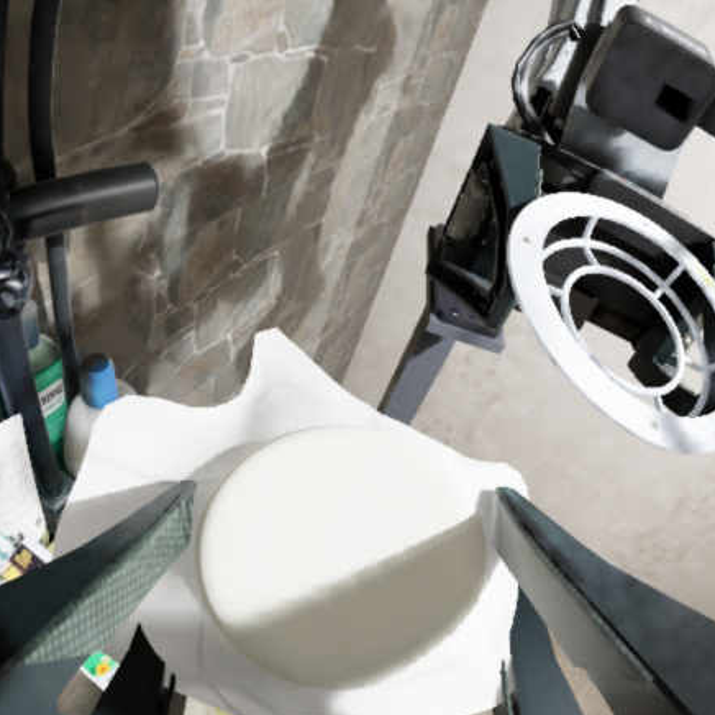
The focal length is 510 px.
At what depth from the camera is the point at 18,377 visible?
31.4cm

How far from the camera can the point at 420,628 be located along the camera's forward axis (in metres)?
0.075

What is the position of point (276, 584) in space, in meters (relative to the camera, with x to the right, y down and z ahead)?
(-0.013, 0.038, 0.079)

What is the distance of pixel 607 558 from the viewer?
66.33 inches

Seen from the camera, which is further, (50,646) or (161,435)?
(161,435)

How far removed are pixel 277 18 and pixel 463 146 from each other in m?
0.865

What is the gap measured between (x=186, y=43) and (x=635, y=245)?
0.379 meters

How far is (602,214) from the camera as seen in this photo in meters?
0.143

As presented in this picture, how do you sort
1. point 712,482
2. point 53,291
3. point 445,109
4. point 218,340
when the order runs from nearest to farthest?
point 53,291
point 218,340
point 445,109
point 712,482

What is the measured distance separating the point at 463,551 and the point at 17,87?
0.351m

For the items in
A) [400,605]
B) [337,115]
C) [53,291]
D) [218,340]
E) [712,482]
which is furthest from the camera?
[712,482]

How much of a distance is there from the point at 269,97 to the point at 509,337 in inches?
42.77

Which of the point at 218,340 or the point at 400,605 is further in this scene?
the point at 218,340

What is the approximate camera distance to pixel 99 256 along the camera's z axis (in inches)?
16.23

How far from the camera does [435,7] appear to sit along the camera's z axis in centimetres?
74.8

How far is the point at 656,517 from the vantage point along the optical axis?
1494 millimetres

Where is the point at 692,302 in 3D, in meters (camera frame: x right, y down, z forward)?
(0.127, -0.020, 0.163)

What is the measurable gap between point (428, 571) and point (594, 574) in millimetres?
30

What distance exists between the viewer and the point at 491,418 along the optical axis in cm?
160.6

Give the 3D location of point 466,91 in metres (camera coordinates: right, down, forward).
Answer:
(0.272, -0.655, 1.121)

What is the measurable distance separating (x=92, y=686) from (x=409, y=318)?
1372 mm

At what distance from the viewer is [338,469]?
9.6 cm

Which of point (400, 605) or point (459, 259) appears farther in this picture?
point (459, 259)
